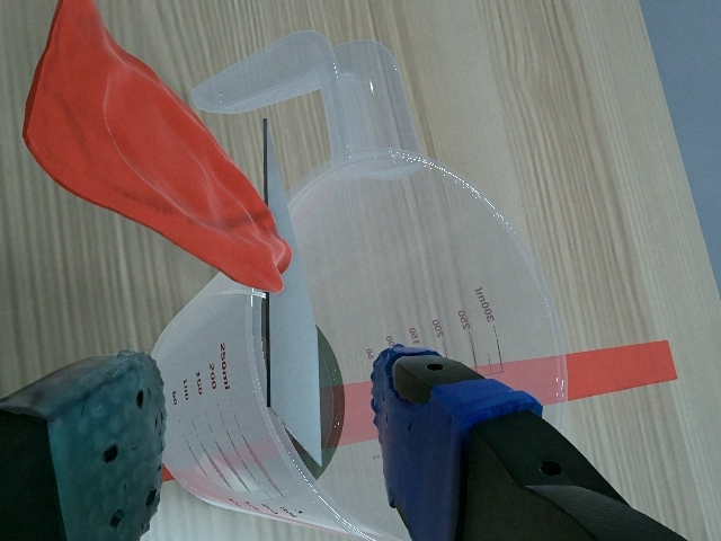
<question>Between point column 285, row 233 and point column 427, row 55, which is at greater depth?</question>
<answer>Probably point column 427, row 55.</answer>
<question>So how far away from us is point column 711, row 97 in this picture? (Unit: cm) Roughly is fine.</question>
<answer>Approximately 97 cm.</answer>
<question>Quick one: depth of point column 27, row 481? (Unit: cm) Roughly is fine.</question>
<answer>It's roughly 8 cm from the lens.</answer>
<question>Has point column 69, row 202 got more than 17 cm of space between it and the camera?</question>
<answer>Yes.</answer>
